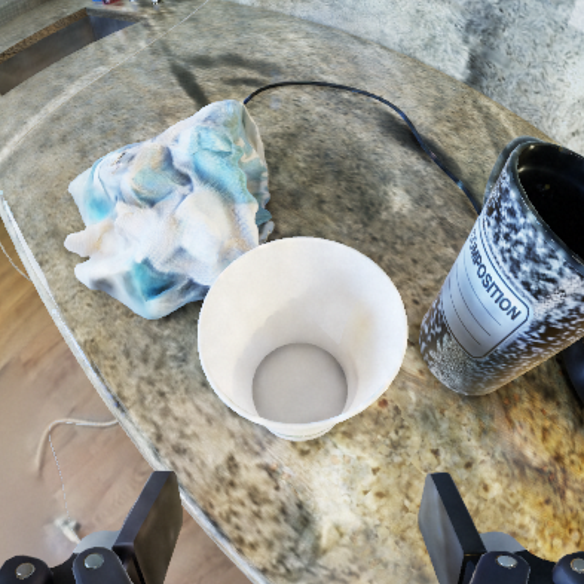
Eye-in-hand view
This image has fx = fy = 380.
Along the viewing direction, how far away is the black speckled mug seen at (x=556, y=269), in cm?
12.3 cm

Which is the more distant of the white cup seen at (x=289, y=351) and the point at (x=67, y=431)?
the point at (x=67, y=431)

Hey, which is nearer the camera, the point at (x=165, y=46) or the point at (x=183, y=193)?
the point at (x=183, y=193)

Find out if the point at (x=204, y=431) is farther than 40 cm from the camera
no

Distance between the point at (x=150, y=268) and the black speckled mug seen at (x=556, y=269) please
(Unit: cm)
24.3 cm

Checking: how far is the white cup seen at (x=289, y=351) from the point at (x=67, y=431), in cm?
115.4 cm

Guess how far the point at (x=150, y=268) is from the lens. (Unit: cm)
26.0 cm

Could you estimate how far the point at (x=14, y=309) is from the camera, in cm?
130.4 cm

